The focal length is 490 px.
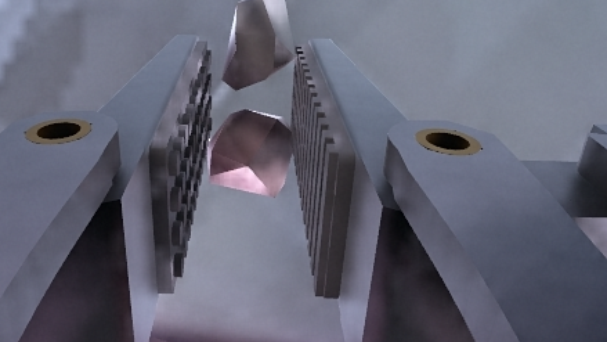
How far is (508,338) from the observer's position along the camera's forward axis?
0.028 metres

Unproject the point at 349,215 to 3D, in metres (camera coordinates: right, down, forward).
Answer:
(0.005, 0.005, 0.061)

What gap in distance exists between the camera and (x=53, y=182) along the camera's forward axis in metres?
0.036

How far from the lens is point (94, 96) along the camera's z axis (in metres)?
0.148

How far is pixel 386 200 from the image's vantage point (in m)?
0.047

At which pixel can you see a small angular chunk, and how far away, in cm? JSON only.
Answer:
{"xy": [245, 153], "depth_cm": 10.4}

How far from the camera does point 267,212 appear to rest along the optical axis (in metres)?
0.176

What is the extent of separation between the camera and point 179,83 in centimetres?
7.5

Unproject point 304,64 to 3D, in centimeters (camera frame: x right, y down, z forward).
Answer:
(0.0, -2.0, 9.0)

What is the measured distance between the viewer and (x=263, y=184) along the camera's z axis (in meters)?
0.112

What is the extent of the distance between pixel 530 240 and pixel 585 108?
0.445ft

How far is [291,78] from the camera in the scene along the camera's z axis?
154 millimetres
